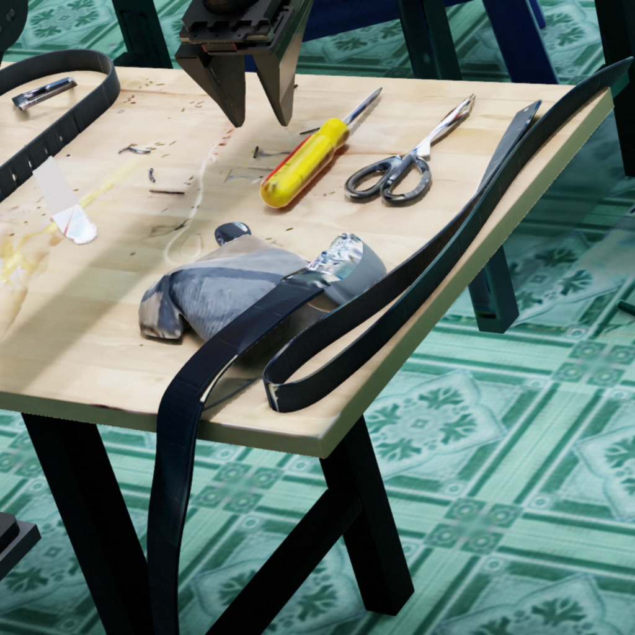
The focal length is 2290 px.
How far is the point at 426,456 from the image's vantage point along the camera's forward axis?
2.437 meters

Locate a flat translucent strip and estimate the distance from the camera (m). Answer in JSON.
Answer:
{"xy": [72, 211], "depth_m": 1.903}

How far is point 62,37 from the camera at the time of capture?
3.643 metres

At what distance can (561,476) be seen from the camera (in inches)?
92.47

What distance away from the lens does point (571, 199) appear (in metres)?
2.815

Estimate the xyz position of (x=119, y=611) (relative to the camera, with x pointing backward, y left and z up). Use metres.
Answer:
(-1.880, 0.163, -0.241)

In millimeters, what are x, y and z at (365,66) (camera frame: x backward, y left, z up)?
(-3279, -69, 360)

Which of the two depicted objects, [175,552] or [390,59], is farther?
[390,59]

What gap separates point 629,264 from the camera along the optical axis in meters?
2.657

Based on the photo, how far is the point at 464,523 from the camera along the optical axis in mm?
2323

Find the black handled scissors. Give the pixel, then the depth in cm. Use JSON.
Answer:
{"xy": [396, 162], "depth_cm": 181.9}

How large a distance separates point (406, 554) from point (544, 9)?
1.219m

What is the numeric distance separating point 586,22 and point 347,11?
487 mm

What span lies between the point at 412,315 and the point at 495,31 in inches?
51.42

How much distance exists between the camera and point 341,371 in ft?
5.194

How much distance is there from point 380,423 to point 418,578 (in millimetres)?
283

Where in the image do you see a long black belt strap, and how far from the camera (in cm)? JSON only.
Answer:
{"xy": [322, 335], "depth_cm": 162.5}

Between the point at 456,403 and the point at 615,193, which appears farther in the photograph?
the point at 615,193

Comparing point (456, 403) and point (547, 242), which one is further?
point (547, 242)

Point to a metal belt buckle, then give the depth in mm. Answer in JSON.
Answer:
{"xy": [19, 99], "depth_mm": 2099}

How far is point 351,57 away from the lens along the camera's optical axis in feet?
10.874

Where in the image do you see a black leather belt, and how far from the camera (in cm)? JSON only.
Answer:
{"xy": [15, 79], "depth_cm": 214.8}
